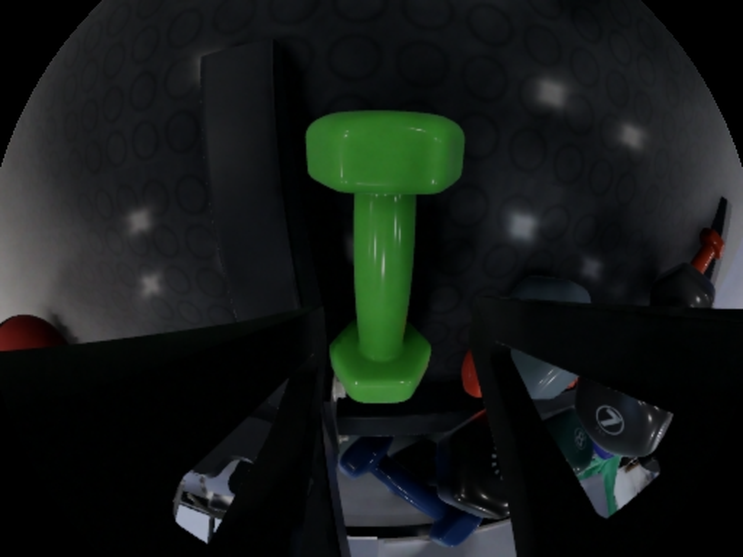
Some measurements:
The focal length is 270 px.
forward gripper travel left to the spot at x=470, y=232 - 9 cm
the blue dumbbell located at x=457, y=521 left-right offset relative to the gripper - 8 cm right
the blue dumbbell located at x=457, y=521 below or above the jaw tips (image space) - below
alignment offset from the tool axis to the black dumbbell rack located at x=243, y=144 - 7 cm left / 6 cm up
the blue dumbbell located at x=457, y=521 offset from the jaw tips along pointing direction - 2 cm
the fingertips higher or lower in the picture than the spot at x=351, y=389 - higher
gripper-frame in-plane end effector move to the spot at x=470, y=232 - 5 cm right / 1 cm up
